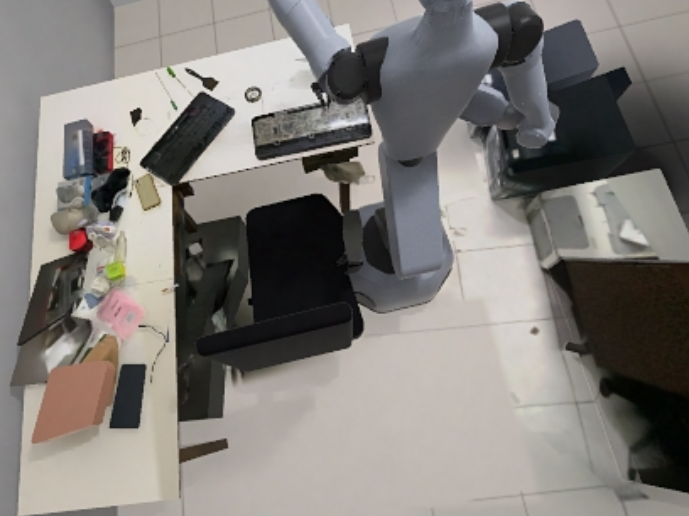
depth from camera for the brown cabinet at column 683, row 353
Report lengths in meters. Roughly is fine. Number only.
1.8
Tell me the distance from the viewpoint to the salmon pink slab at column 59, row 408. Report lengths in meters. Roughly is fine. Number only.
1.1
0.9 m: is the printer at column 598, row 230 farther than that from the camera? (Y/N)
Y
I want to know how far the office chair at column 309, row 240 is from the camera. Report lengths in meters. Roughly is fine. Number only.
1.7
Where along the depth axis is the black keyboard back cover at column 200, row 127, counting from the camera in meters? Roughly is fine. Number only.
1.6
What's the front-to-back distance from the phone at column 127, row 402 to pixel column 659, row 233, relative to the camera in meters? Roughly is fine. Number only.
0.8
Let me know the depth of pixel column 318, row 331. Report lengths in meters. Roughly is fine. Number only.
1.0
